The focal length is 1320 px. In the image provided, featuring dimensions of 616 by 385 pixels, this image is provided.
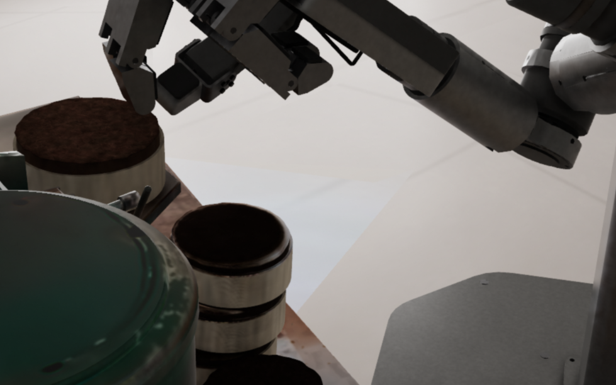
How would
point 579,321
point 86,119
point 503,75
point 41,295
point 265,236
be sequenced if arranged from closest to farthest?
point 41,295, point 86,119, point 503,75, point 265,236, point 579,321

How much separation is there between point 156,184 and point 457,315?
3.320 feet

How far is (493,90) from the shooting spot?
0.896 meters

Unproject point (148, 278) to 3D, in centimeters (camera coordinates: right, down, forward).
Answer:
(-6.4, 3.5, 52.8)

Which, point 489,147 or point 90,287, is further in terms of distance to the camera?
point 489,147

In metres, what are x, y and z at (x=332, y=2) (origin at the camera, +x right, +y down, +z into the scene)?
(0.014, -0.109, 0.757)

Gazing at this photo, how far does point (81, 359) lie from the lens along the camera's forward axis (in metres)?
0.483

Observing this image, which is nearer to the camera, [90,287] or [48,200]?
[90,287]

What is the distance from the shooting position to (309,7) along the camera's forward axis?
0.752 m

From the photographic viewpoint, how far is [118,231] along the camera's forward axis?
558 mm

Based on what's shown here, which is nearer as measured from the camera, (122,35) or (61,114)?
(122,35)

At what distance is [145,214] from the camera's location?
82.5 cm

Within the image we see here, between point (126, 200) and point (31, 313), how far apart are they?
7.88 inches

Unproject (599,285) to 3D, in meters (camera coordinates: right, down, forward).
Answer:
(0.325, 0.104, 1.468)

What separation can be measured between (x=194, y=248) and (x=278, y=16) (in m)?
0.190

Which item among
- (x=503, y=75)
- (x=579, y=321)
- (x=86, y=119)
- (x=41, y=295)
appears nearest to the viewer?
(x=41, y=295)

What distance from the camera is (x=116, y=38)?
31.22 inches

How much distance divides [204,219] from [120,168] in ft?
0.700

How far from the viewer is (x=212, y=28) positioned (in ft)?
2.523

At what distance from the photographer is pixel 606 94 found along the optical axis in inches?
33.62

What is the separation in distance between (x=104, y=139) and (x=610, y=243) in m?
0.761

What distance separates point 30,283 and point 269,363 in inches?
18.85

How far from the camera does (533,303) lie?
1813 millimetres
